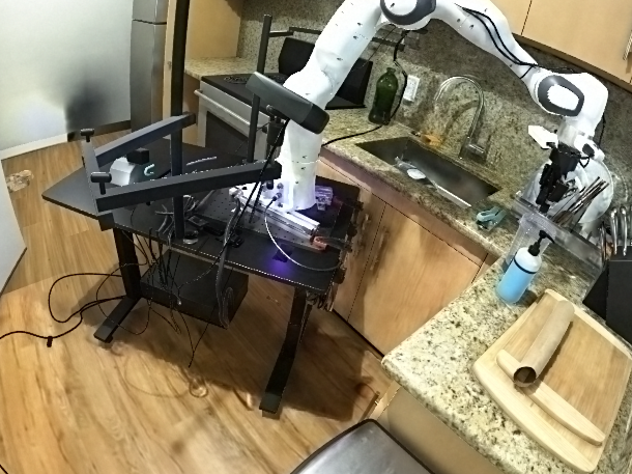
[request] Pick the farther one: pixel (421, 45) or the soap pump bottle at (518, 274).
[reply] pixel (421, 45)
[request] What's the distance from my viewpoint to pixel (310, 20) (cm)? No need to be exact.
[reply] 201
[request] I need to know which of pixel (333, 112) and pixel (561, 105) is farther from the camera.
[reply] pixel (333, 112)
